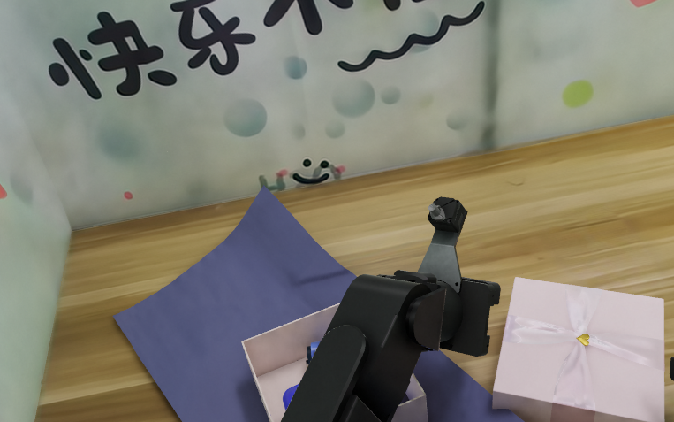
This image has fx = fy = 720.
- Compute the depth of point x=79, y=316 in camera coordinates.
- roughly 95.0 centimeters
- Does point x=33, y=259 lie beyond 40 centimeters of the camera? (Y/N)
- Y
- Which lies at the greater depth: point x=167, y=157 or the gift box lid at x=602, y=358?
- point x=167, y=157
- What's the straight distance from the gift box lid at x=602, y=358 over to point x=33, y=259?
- roughly 68.6 centimeters
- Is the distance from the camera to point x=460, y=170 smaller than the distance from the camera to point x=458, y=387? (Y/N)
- N
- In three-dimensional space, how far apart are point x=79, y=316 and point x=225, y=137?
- roughly 30.6 centimeters
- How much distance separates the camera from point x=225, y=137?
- roughly 99.9 centimeters
